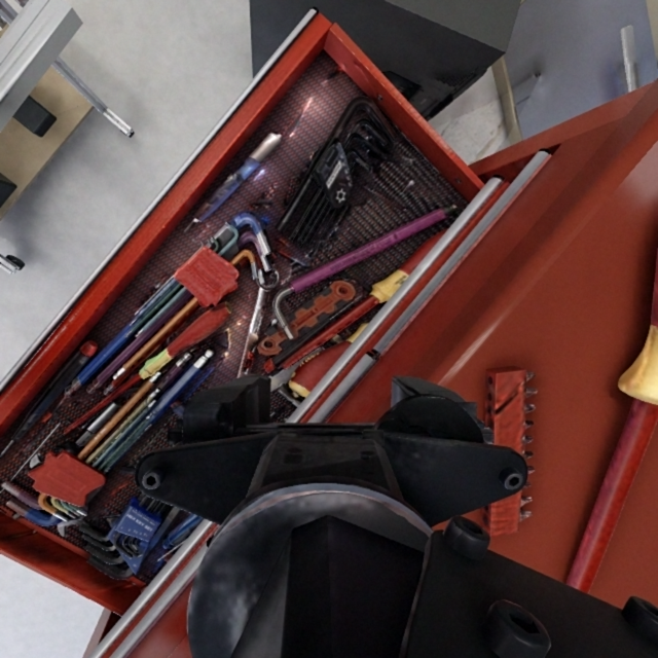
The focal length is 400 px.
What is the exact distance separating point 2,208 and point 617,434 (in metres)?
1.215

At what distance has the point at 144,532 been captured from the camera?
0.363m

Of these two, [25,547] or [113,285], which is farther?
[25,547]

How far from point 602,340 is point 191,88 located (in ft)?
3.809

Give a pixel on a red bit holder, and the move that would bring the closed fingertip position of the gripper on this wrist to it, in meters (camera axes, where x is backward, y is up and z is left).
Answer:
(501, 379), offset (-0.020, 0.007, -0.080)

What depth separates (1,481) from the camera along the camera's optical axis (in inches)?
14.07

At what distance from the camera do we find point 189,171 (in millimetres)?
317

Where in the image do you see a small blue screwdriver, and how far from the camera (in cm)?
[267,143], 34.5 cm

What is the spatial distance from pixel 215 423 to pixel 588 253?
0.621 feet

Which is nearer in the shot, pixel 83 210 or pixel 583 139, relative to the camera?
pixel 583 139

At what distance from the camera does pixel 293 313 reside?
1.222ft

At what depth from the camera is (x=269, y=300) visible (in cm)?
37.4

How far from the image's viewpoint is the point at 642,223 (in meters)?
0.198

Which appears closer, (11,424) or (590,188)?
(590,188)

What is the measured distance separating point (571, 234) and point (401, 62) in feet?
2.544

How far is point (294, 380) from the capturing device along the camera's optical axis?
37.3 centimetres

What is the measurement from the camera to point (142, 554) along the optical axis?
37.4cm

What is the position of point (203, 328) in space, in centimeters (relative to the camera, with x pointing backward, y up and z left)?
(-34.3, 0.0, 10.8)

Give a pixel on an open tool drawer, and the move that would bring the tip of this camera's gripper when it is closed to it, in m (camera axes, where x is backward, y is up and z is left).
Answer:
[121, 270], offset (-0.152, 0.077, 0.165)

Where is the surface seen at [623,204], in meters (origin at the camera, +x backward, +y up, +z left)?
(-0.195, 0.061, -0.143)
